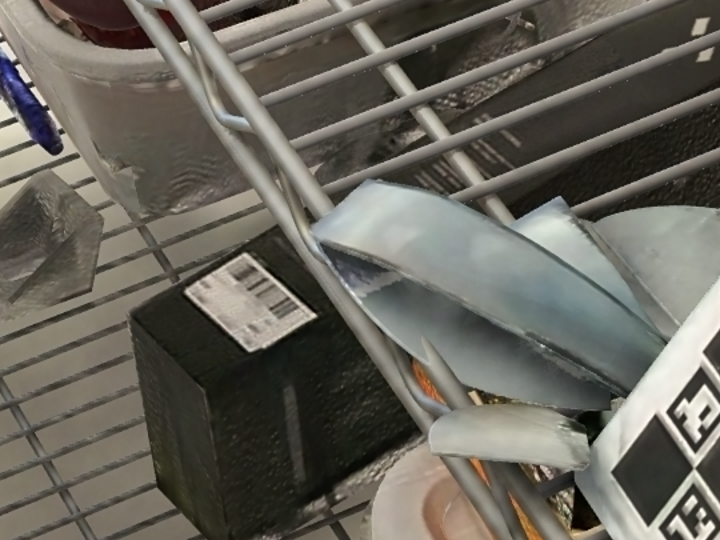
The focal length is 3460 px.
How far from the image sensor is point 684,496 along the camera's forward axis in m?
0.831

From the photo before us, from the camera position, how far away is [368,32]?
98.4 cm

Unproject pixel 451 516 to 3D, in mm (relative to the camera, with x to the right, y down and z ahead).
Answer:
(37, 100, 1400)

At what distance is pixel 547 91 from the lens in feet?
5.351

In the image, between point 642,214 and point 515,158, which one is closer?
point 642,214

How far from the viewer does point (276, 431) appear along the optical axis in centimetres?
156.1

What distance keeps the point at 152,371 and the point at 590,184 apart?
0.225 meters

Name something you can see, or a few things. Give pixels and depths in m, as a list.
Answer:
- blue cylinder (50, 138): 1.778 m

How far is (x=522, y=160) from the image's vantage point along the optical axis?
1600 millimetres

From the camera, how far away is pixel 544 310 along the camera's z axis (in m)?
0.869

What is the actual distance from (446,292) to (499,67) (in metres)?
0.120

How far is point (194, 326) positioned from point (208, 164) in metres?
0.198

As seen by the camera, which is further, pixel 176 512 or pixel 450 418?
pixel 176 512

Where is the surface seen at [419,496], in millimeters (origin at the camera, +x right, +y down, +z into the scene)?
(24, 92, 1397)

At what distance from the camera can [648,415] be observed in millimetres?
845

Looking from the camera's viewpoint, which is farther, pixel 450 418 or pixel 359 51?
pixel 359 51

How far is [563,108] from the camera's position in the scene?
63.87 inches

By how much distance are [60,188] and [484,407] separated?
0.868 meters
